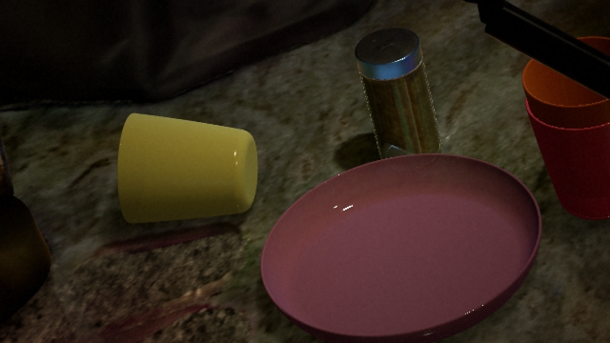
The spot at pixel <577, 70> vs the yellow plastic cup at <184, 184>: is the first one nearer the camera? Yes or no?
=> Yes.
The pink plastic plate at <367, 280> vs the spot at pixel <140, 39>: is the first one nearer the camera? Yes or no?
=> Yes.
Distance between the spot at pixel <28, 245> and the yellow plastic cup at <184, 184> please
In meters, please. Just the number.
=> 0.12
